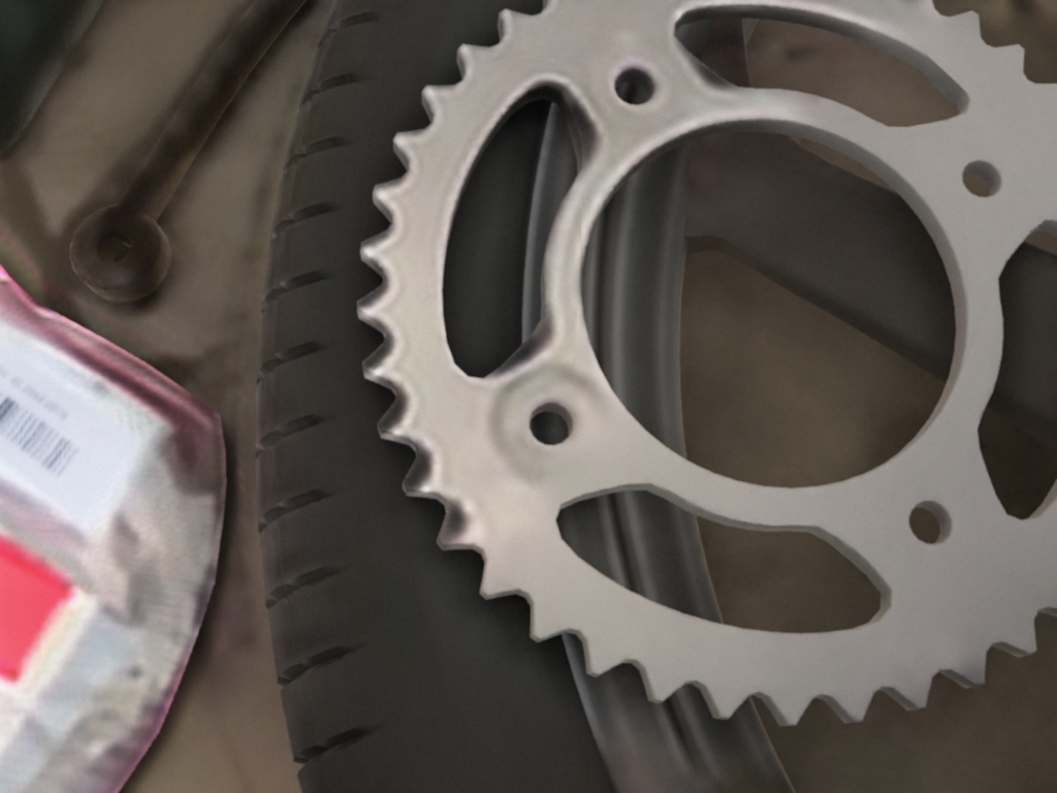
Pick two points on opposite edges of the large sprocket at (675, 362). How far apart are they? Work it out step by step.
Real span ≈ 12.7 cm
Opposite edges: (362, 362), (1000, 362)
Span in pixels = 1000 − 362 = 638 px
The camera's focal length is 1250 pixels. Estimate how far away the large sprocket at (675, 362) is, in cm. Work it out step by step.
Depth = focal length × real span / span in pixels = 1250 × 12.7 / 638 = 24.9 cm
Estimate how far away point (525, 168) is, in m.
0.270
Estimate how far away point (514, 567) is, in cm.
23.1
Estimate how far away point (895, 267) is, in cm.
28.4
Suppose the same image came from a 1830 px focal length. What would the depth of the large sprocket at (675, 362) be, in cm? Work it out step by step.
Depth = focal length × real span / span in pixels = 1830 × 12.7 / 638 = 36.4 cm
